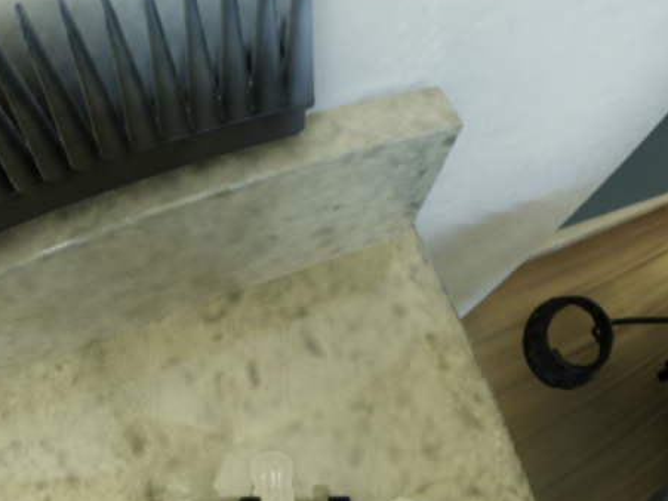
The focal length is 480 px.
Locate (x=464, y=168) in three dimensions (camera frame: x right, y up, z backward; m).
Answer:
(0.060, 0.038, -0.215)

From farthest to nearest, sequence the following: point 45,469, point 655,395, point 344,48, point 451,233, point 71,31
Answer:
1. point 655,395
2. point 451,233
3. point 45,469
4. point 344,48
5. point 71,31

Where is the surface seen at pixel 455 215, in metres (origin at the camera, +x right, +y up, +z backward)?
(0.069, 0.020, -0.266)

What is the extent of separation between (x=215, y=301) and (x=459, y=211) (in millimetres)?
145

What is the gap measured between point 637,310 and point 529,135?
121.8 cm

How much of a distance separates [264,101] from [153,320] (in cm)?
11.4

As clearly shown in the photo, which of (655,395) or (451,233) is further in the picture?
(655,395)

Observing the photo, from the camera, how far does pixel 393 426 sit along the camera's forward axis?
180mm

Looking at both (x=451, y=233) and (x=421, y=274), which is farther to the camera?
(x=451, y=233)

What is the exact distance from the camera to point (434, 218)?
25.8cm

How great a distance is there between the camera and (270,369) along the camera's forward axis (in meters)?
0.184

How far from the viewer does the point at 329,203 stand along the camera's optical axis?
159 millimetres

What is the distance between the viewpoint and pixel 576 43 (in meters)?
0.154

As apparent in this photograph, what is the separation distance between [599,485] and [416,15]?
1200 mm

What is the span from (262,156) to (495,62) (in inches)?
3.38

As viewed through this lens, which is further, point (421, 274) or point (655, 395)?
point (655, 395)

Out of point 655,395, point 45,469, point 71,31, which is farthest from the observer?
point 655,395

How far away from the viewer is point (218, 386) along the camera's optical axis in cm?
17.9

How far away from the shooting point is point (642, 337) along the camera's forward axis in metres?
1.113

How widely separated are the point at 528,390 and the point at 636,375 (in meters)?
0.350

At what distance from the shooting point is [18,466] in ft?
0.504

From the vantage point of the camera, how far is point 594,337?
3.560 feet

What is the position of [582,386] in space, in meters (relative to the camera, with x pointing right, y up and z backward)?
(0.618, -0.316, -1.040)
